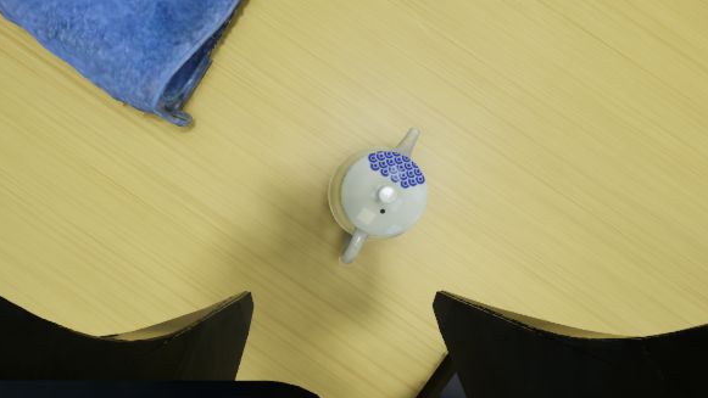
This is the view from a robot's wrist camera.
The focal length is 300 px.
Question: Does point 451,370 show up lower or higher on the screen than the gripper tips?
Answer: lower

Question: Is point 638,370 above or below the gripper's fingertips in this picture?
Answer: below

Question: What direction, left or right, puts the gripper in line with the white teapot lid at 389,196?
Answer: right

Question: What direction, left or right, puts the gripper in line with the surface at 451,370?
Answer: right

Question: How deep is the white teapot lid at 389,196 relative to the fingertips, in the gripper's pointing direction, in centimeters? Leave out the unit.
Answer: 7.7

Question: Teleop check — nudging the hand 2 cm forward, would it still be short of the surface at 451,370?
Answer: yes

